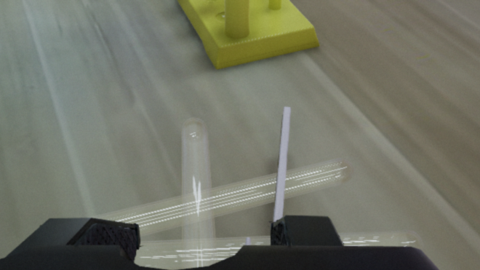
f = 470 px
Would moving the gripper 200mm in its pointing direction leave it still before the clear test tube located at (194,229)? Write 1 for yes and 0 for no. 0
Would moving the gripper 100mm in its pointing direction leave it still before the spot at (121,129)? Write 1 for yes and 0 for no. 1
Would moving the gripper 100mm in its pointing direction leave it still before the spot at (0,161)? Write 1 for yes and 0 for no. 1
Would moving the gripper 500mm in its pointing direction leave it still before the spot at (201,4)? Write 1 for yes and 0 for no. 0
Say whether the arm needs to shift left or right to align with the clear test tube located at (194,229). left
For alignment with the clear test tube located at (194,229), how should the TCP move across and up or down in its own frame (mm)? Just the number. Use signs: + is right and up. (-10, -33)
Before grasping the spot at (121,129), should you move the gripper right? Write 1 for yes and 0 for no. 0
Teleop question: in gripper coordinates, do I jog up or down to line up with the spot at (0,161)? down
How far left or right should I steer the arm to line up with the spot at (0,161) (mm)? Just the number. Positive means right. -124
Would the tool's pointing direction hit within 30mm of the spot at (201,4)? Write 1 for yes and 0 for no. 0
